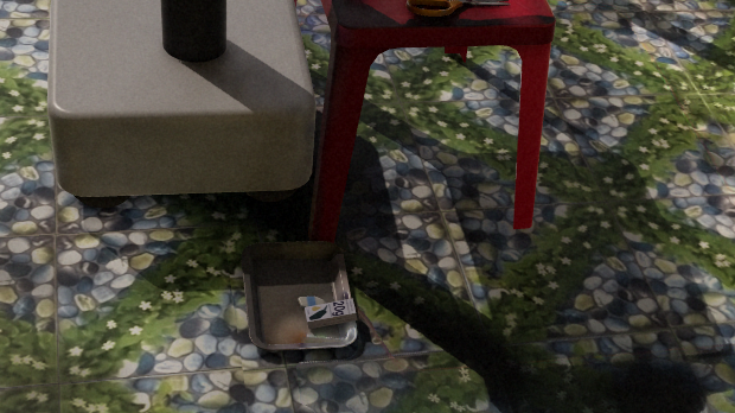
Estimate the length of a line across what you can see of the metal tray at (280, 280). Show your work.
Actual size ~ 20.6 cm
Edges: (245, 300), (349, 290)
Apparent size = sqrt((349 - 245)**2 + (300 - 290)**2) = 104 px
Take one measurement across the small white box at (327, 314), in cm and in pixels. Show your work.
Actual size ~ 9.5 cm
Edges: (307, 318), (355, 309)
Apparent size = sqrt((355 - 307)**2 + (318 - 309)**2) = 49 px
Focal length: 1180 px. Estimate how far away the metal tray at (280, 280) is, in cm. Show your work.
Distance = focal length * actual size / apparent size = 1180 * 20.6 / 104 = 233.7 cm
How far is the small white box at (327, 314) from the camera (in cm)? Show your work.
Distance = focal length * actual size / apparent size = 1180 * 9.5 / 49 = 228.8 cm
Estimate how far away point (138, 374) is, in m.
2.151
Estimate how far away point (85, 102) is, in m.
2.262
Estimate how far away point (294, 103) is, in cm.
234.9
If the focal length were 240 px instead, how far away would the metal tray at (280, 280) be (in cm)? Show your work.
Distance = focal length * actual size / apparent size = 240 * 20.6 / 104 = 47.5 cm
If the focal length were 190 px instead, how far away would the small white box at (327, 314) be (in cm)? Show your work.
Distance = focal length * actual size / apparent size = 190 * 9.5 / 49 = 36.8 cm
